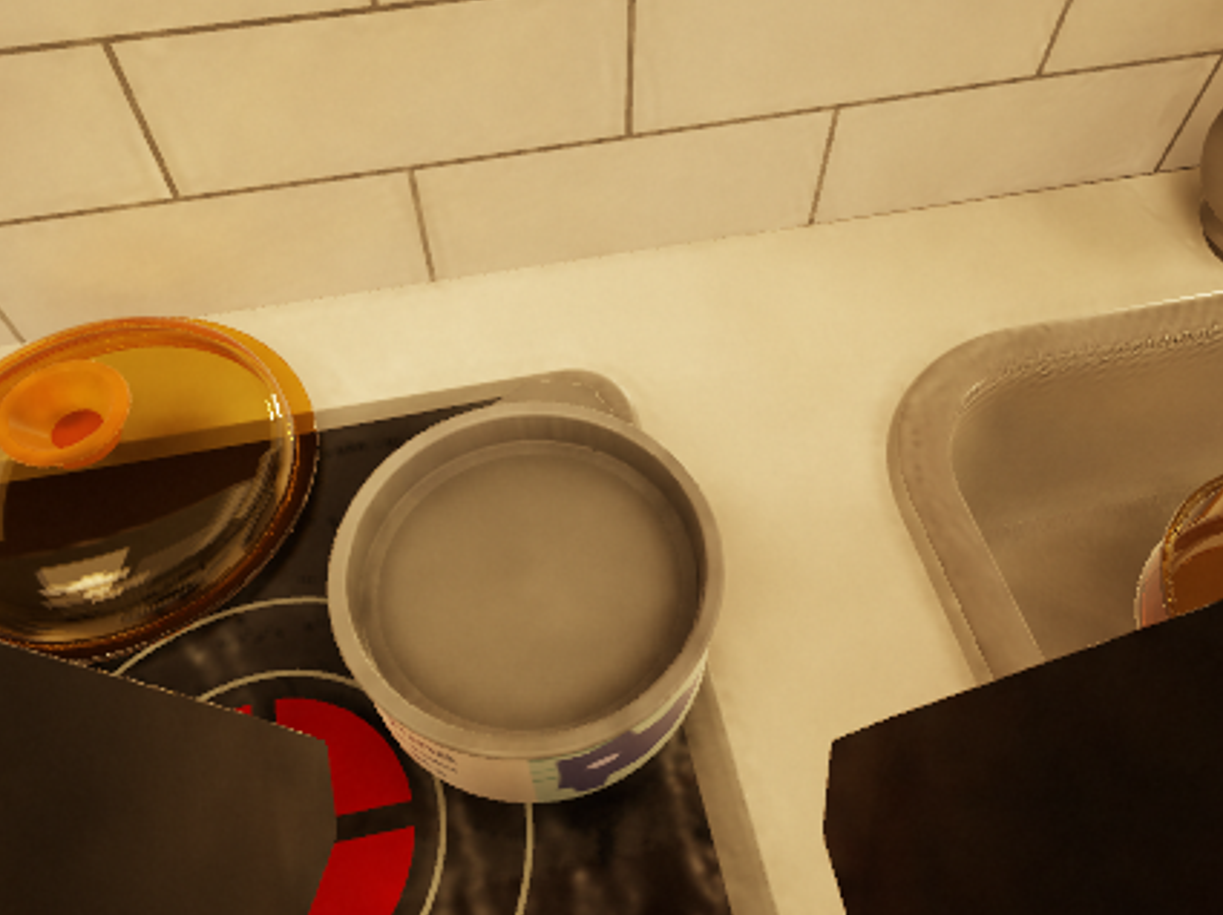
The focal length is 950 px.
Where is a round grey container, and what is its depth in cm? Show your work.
Pixel: (490, 634)
Edges: (424, 431), (647, 759)
Apparent span = √((647 - 424)² + (759 - 431)²) = 397 px
True span ≈ 6.9 cm
Distance from the camera = focal length × true span / apparent span = 950 × 6.9 / 397 = 16.5 cm
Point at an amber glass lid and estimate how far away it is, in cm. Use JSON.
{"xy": [53, 481], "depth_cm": 18.0}
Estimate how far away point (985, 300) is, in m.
0.23
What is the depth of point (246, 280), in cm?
22.7
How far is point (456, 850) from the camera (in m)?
0.16
